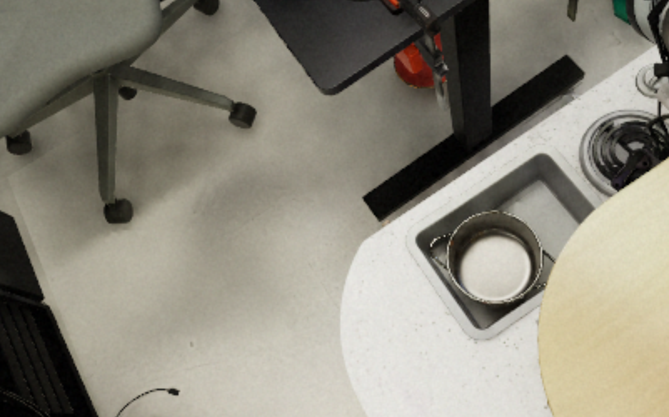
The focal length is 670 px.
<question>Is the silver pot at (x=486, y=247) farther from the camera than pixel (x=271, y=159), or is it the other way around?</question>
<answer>pixel (x=271, y=159)</answer>
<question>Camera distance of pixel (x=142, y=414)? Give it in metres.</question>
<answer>1.53m</answer>
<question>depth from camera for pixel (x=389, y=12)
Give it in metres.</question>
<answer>0.90m</answer>
